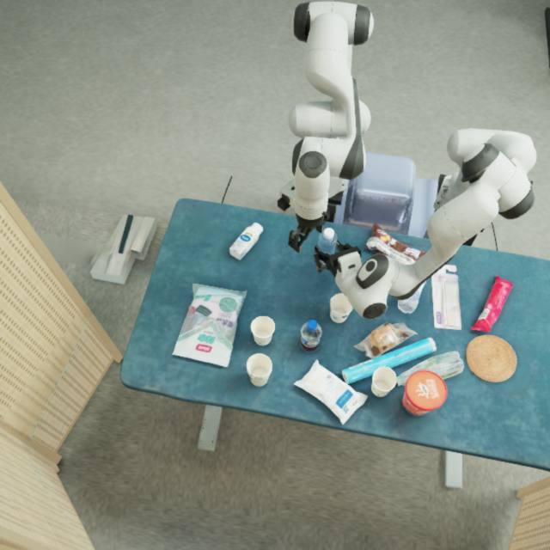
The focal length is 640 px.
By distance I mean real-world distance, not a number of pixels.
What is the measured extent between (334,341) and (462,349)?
402 millimetres

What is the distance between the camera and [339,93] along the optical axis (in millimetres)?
1621

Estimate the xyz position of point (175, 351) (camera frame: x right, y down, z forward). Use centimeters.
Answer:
(-30.5, 23.7, 197.2)

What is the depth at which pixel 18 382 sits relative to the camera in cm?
209.6

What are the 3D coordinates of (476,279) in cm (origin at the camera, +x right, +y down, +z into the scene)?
(67.1, 1.6, 213.4)

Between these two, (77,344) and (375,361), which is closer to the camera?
(375,361)

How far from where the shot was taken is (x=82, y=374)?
2.508m

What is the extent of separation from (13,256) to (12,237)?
0.062 m

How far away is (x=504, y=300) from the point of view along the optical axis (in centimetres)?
208.1

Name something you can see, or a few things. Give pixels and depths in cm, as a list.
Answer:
- brown bread [383, 338]: 195.1 cm
- blue roll [407, 351]: 195.3 cm
- brown woven round coaster [485, 357]: 199.0 cm
- red snack package [498, 290]: 207.3 cm

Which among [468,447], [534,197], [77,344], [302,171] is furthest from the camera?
[77,344]

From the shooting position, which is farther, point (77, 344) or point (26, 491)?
point (77, 344)

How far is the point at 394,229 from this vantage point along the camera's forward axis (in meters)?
2.406

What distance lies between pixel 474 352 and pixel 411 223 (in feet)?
2.674

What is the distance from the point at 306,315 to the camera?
205.4 cm

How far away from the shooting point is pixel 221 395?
1.919m

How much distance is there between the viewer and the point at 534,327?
205.2cm

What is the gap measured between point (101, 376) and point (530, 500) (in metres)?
1.754
